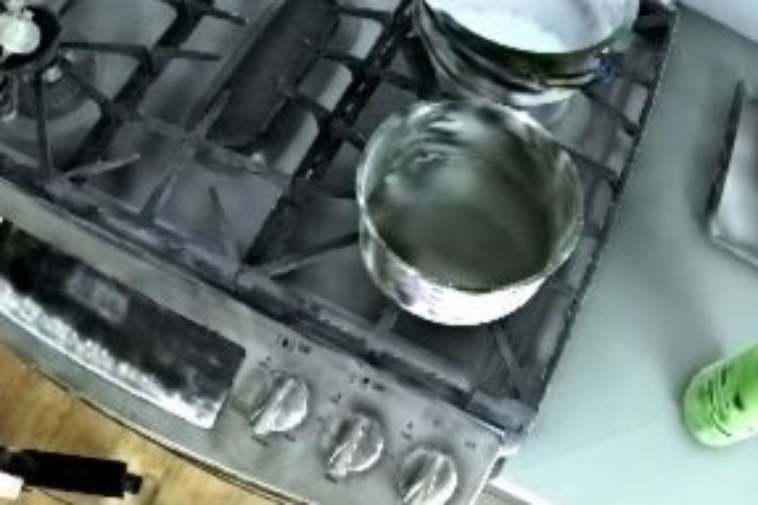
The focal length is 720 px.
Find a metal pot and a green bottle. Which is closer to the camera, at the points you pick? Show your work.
Metal pot: pixel (471, 181), depth ≈ 63.0 cm
Green bottle: pixel (738, 389), depth ≈ 48.9 cm
Depths: 48.9 < 63.0
Closer: green bottle
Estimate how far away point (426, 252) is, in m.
0.611
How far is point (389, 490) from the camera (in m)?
0.592
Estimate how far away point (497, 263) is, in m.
0.603
